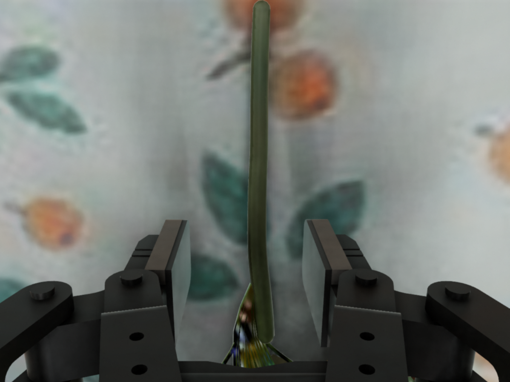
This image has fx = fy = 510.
> Distance of the surface at x=228, y=139 from the gripper fingertips?
around 4.1 cm
> how much further does the gripper need to advance to be level with the surface at x=437, y=69
around 2.6 cm
> How far away is the surface at x=53, y=127 from the hand's fingertips?
around 7.7 cm
> Quick one: lateral offset from the jaws to the surface at x=437, y=69?
right by 6.1 cm
> In the image seen by the wrist camera, must the arm shift upward or downward to aim at the surface at x=437, y=69?
up
